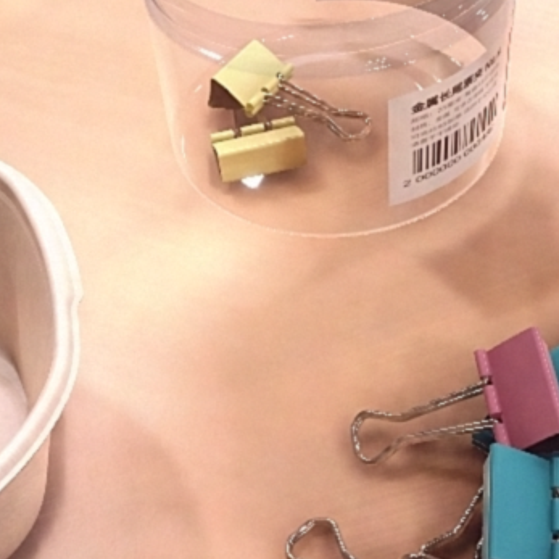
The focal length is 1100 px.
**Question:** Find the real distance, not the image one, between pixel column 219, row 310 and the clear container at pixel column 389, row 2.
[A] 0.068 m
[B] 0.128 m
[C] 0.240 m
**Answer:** B

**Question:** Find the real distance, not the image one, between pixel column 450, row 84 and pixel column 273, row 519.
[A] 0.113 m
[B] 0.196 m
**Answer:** A

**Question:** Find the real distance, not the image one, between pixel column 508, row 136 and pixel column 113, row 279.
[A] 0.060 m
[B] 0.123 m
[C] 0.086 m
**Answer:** B

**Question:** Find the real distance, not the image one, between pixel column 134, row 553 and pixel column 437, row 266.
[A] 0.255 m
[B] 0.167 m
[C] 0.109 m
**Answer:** C

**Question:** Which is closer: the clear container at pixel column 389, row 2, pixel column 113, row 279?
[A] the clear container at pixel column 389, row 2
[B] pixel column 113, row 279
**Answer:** B

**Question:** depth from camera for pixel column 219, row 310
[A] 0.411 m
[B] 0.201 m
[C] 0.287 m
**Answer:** C

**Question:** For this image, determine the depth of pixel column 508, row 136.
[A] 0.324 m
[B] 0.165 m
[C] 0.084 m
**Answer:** A

